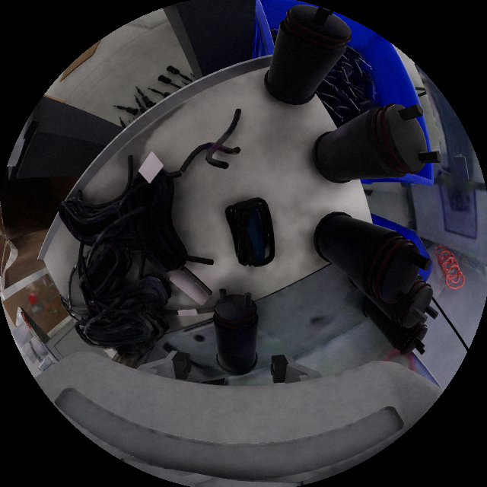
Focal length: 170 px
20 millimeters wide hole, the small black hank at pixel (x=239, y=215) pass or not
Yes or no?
No.
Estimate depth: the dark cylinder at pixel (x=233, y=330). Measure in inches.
4.9 inches.
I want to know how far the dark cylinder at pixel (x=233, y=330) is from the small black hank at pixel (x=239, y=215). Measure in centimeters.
9.0 centimeters.
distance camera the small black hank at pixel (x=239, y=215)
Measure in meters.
0.118 meters.
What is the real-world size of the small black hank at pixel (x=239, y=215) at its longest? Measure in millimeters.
52 millimeters.
